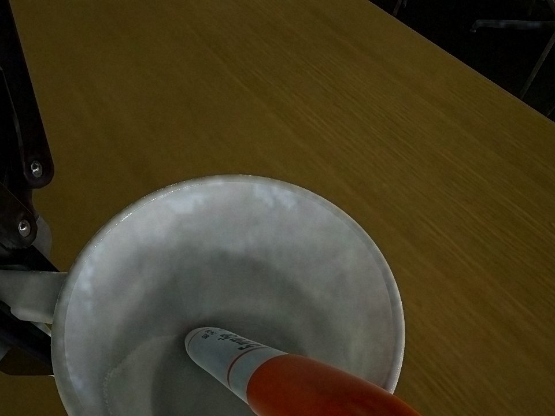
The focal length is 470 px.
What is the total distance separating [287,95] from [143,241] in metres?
0.253

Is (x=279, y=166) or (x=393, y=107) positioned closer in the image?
(x=279, y=166)

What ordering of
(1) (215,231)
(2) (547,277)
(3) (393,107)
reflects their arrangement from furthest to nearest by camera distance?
1. (3) (393,107)
2. (2) (547,277)
3. (1) (215,231)

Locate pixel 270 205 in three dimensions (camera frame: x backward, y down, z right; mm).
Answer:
(-161, -1, -2)

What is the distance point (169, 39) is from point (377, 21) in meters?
0.200

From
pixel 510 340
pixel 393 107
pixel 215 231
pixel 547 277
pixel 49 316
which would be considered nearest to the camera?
pixel 49 316

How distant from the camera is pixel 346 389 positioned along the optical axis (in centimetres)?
9.2

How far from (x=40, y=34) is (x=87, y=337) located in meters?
0.366

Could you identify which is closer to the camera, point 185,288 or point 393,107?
point 185,288

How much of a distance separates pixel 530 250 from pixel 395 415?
0.262m

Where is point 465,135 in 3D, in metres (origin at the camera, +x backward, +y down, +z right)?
(-0.365, -0.056, 0.146)

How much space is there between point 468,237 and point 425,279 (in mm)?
47

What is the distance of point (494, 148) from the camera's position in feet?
1.175

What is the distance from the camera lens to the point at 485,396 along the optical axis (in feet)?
0.794

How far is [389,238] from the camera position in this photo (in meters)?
0.299

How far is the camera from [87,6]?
17.25 inches

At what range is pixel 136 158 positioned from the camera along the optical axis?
0.326 metres

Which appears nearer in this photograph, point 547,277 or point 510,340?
point 510,340

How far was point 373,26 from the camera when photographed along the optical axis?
0.451 meters

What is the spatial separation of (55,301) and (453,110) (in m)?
0.341

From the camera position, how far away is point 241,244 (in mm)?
176

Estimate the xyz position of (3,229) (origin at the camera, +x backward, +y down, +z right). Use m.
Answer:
(-0.129, 0.006, -0.075)

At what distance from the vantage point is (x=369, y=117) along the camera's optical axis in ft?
1.214
